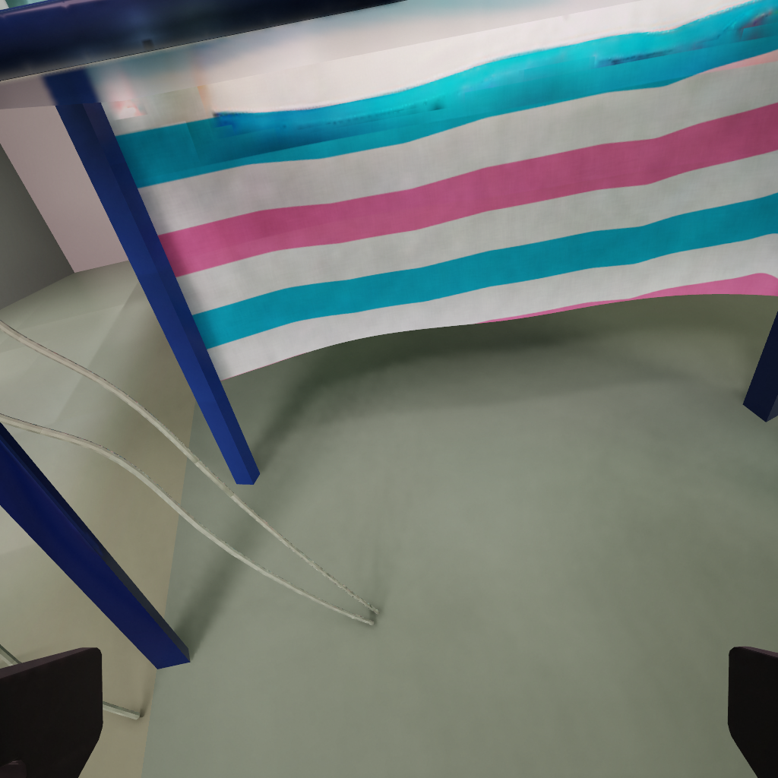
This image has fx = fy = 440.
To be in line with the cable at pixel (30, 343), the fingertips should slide 26 cm to the left.
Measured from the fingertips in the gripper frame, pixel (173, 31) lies 13 cm to the left, 25 cm up and 20 cm forward.
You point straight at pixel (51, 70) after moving 21 cm to the left and 24 cm up.
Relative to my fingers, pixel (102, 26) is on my left.
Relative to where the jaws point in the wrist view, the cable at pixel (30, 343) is 7 cm up.
